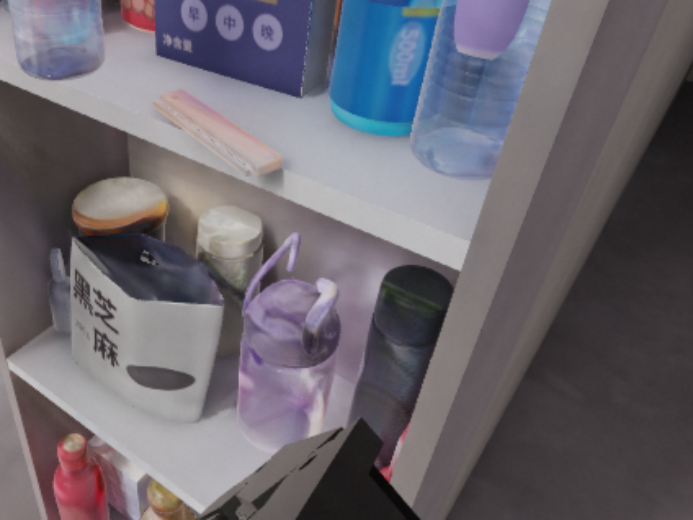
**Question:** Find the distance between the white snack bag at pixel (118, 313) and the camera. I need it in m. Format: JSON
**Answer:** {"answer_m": 0.599}

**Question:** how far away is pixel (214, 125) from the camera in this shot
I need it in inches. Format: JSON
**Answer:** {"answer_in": 14.4}

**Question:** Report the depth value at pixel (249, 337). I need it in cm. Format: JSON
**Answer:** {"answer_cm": 58.6}

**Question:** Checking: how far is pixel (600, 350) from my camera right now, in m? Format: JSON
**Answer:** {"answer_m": 1.580}

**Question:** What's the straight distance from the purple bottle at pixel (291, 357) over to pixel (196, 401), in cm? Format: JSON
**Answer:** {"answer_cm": 14.7}

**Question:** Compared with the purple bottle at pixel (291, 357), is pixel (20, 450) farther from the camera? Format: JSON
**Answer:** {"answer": true}

